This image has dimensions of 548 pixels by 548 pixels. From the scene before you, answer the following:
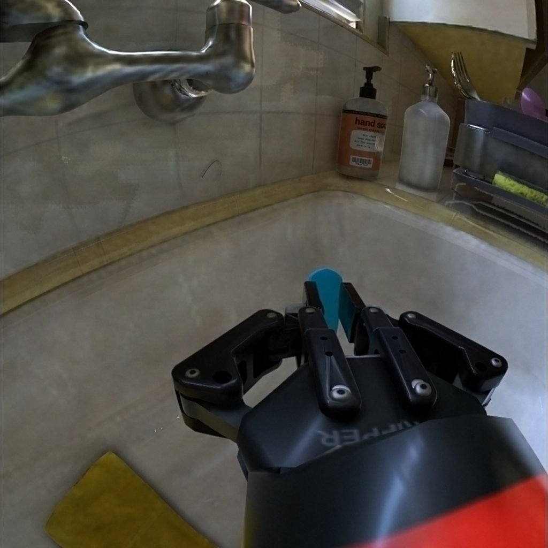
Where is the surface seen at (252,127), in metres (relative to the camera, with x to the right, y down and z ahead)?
(-0.024, -0.166, 0.279)

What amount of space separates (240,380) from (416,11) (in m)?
0.673

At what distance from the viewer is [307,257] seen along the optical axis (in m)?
0.383

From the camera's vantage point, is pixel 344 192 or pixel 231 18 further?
pixel 344 192

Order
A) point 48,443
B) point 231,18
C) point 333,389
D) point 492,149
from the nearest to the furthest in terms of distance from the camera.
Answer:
point 333,389 < point 231,18 < point 48,443 < point 492,149

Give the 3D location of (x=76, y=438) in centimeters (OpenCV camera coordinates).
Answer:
(-19.1, 15.9, 18.1)

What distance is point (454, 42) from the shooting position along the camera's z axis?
1.191 feet

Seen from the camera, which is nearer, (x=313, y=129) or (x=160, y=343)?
(x=160, y=343)

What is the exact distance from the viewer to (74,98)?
3.16 inches

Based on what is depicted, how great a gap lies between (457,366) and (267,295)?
259 millimetres

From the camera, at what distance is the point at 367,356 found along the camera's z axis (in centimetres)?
9.7

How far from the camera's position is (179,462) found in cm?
20.7

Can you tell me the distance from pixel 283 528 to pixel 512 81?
101.3 cm

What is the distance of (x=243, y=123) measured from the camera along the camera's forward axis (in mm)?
267

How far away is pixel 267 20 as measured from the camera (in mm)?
215

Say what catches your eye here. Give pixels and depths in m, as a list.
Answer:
- sponge (523, 187): 0.201 m
- white soap dispenser (432, 137): 0.323 m
- hand soap bottle (354, 137): 0.359 m
- grey utensil caddy (489, 118): 0.242 m

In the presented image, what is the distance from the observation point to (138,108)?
18.3 cm

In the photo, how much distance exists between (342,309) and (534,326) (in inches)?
12.27
